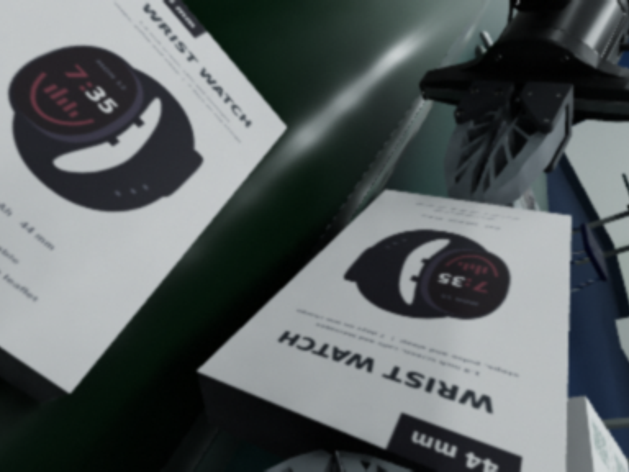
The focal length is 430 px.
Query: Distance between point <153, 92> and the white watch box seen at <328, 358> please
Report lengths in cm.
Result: 12.6 cm
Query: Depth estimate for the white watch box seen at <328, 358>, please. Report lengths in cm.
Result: 13.1 cm
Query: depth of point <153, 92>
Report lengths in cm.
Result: 17.4 cm
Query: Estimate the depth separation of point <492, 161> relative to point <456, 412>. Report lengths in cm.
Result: 12.3 cm
